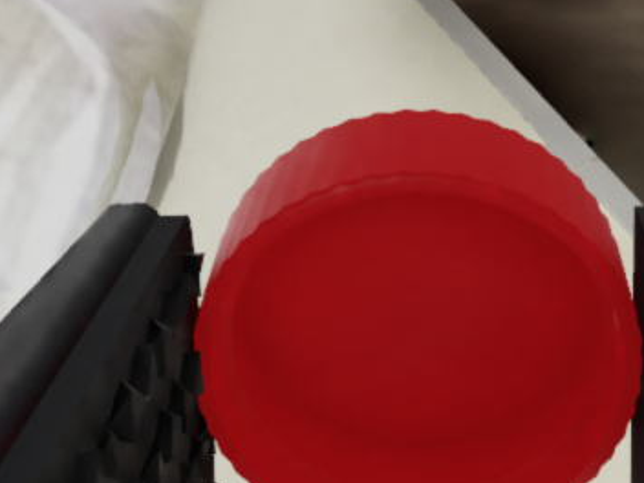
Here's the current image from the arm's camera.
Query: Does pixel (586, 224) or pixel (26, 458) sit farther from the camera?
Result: Pixel (586, 224).
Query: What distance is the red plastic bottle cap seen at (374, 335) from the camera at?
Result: 9.7cm.
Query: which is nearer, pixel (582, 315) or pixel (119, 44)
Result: Pixel (582, 315).
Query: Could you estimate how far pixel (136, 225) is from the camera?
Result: 8.5cm.
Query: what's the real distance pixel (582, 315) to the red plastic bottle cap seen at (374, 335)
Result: 1.6cm.
